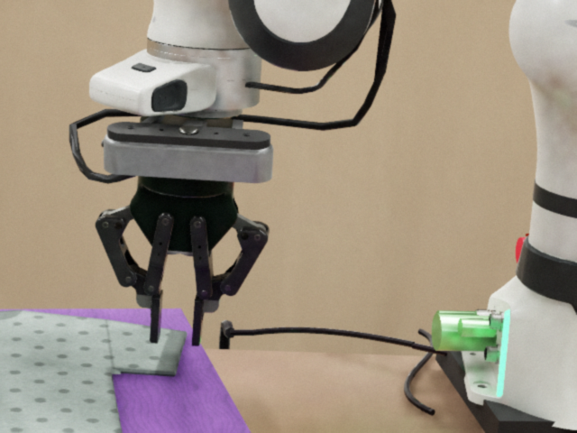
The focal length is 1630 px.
point (x=335, y=235) distance from viewpoint:
9.7 ft
point (x=515, y=189) depth (from camera):
9.9 ft
range to point (x=32, y=186):
9.3 ft
point (x=88, y=342) z distance from camera:
4.3 ft
point (x=193, y=241) camera range:
4.2 ft
point (x=59, y=131) z distance from camera:
9.3 ft
point (x=489, y=19) observed depth:
9.6 ft
3D distance between point (x=489, y=19) and point (x=88, y=342):
5.7 ft
